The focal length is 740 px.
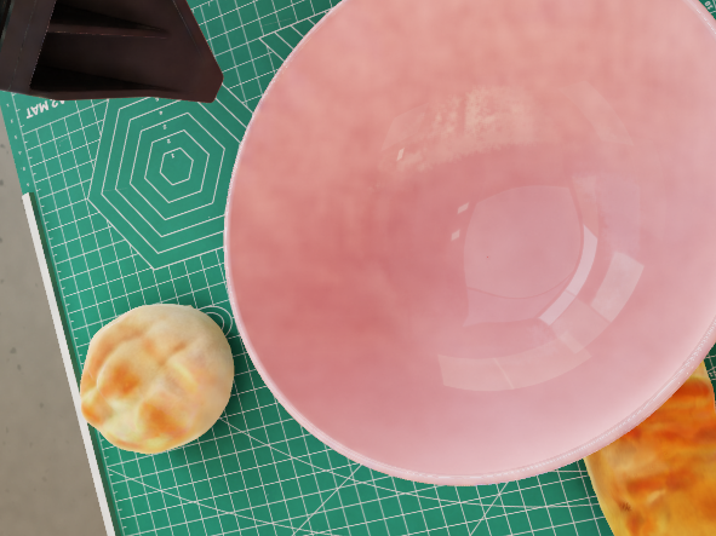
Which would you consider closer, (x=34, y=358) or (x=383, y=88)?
(x=383, y=88)

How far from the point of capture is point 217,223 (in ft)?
1.313

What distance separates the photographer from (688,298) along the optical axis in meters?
0.274

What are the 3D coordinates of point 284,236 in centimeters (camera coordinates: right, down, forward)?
(-3.4, -1.4, 33.4)

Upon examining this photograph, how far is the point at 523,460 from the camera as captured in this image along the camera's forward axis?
246mm

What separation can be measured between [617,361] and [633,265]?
4.2 cm

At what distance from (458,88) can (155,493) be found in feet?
0.891

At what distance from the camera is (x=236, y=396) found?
39.9cm

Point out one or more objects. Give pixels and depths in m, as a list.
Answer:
- pink bowl (416, 229): 0.361 m
- light brown bread (165, 363): 0.362 m

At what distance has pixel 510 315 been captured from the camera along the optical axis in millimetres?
336

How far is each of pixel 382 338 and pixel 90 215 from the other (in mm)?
193

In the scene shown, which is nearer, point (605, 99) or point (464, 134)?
point (605, 99)

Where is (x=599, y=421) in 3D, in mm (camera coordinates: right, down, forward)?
(83, 53, 259)

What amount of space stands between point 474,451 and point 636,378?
0.065 m

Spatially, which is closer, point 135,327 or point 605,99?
point 605,99

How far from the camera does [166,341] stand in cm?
36.2

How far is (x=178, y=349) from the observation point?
0.363m

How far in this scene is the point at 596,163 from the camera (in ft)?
1.064
